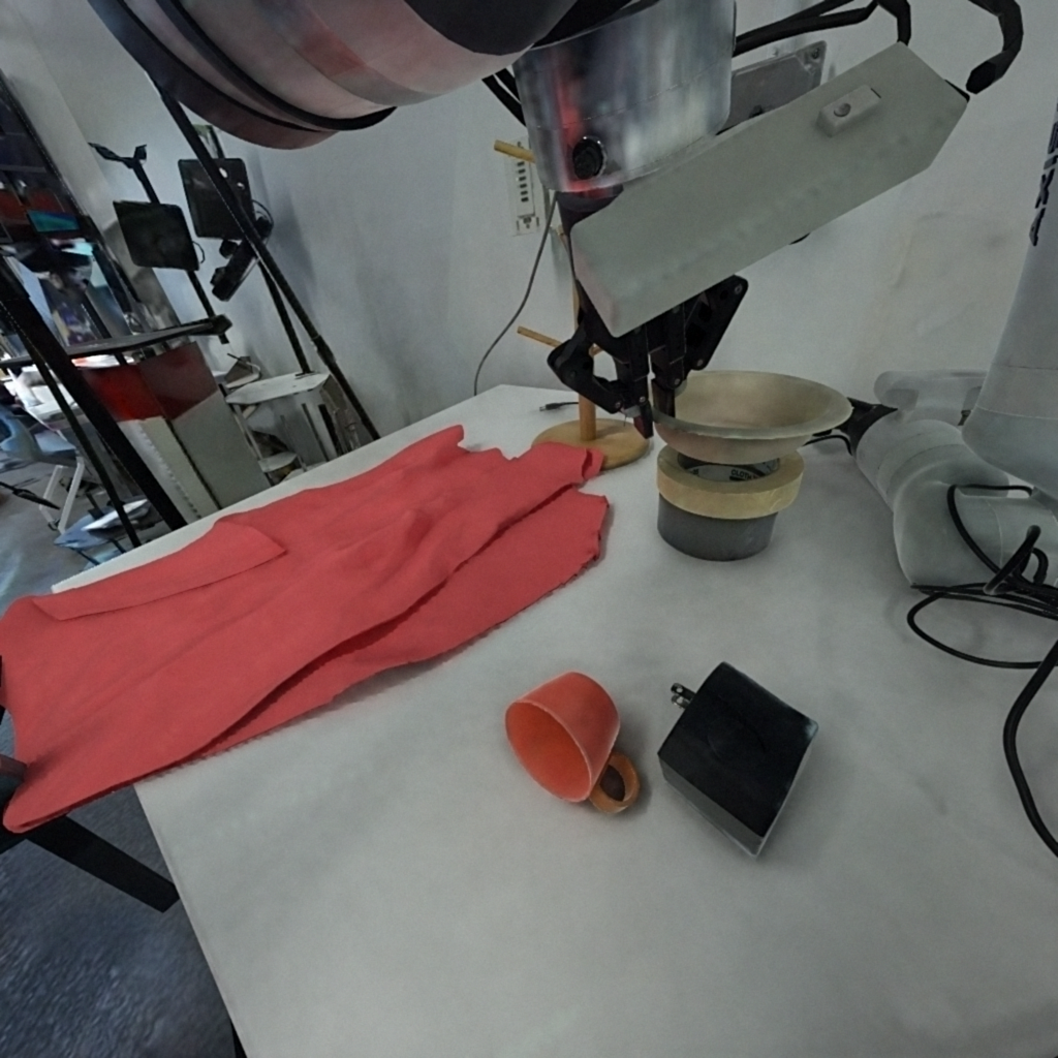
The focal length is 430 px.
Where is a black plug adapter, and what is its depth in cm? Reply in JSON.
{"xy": [715, 769], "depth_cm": 19.0}
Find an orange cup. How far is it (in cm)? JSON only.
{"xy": [563, 739], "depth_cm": 25.7}
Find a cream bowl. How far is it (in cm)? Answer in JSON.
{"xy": [722, 416], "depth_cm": 40.4}
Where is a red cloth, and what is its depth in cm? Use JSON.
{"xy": [282, 566], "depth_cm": 43.6}
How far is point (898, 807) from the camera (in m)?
0.210
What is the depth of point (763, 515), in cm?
33.7
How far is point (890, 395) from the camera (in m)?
0.394
